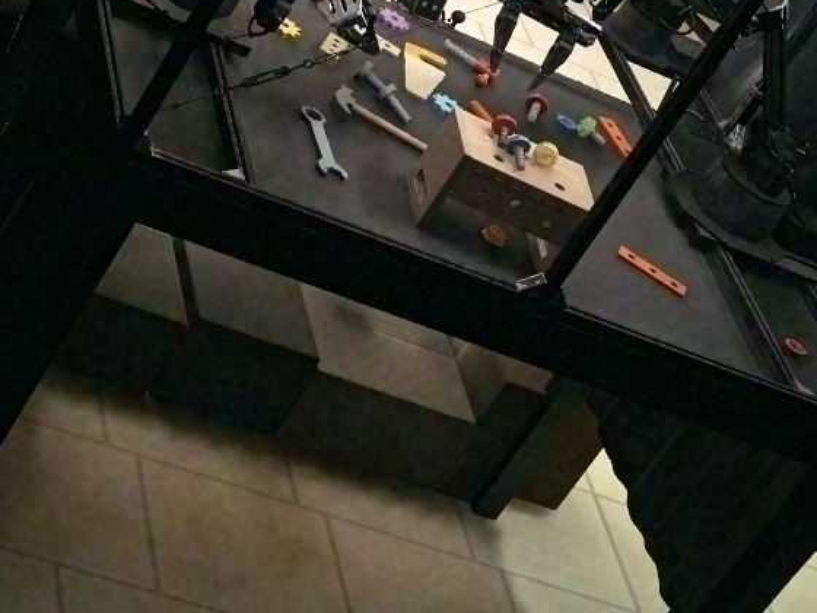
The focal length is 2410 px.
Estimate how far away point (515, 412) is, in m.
4.083
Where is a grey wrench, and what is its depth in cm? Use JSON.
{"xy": [323, 152], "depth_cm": 315.6}
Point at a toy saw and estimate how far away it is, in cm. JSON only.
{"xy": [415, 75], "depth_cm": 352.7}
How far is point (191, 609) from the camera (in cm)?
354.3
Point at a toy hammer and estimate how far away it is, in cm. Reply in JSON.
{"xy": [345, 104], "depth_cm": 328.4}
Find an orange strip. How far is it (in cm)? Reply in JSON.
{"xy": [682, 289], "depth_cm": 340.9}
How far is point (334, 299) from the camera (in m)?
4.173
